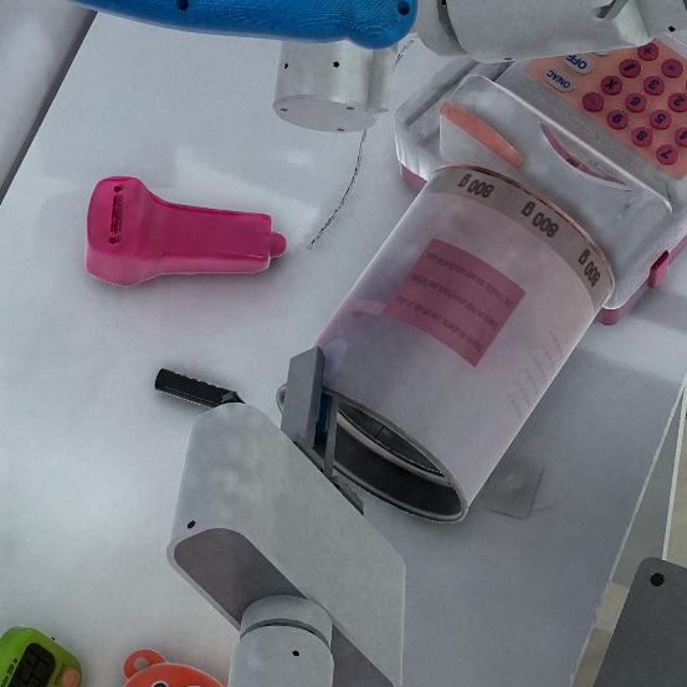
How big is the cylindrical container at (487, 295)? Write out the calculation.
Physical span ≈ 20.8 cm
Edge pixels: (353, 483), (542, 197)
Span in pixels = √((542 - 353)² + (483 - 197)²) = 343 px
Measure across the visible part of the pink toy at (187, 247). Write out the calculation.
Physical span ≈ 11.2 cm
Edge pixels: (87, 220), (263, 269)
Span in pixels = √((263 - 87)² + (269 - 220)²) = 183 px
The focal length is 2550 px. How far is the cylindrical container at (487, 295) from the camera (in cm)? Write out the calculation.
Distance from the camera = focal length · physical span / span in pixels = 2550 · 20.8 / 343 = 154.6 cm
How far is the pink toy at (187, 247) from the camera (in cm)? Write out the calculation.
Distance from the camera = focal length · physical span / span in pixels = 2550 · 11.2 / 183 = 156.1 cm
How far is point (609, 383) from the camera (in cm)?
153.6
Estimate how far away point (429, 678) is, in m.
1.466
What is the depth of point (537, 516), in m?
1.503
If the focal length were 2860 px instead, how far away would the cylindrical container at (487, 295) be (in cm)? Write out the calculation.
Distance from the camera = focal length · physical span / span in pixels = 2860 · 20.8 / 343 = 173.4 cm
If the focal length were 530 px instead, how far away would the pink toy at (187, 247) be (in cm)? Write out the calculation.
Distance from the camera = focal length · physical span / span in pixels = 530 · 11.2 / 183 = 32.4 cm
